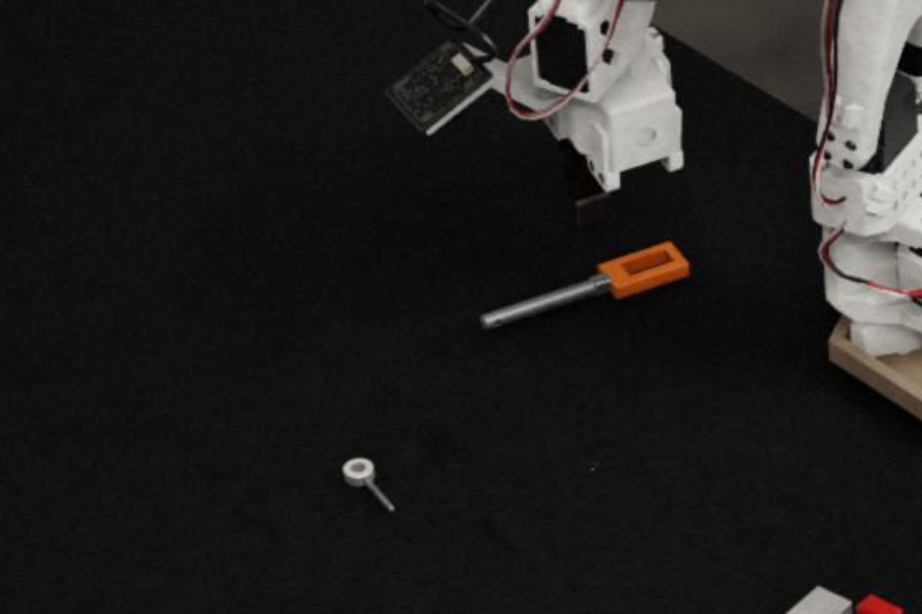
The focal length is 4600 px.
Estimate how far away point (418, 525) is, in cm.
191.6
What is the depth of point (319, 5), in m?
2.205
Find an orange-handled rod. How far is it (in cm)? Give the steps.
Location: (612, 280)
Edge pixels: (479, 324), (683, 256)
Apparent span = √((683 - 479)² + (324 - 256)²) = 215 px
Real span ≈ 9.7 cm
Depth = focal length × real span / apparent span = 4600 × 9.7 / 215 = 207.5 cm
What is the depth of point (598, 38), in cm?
189.8
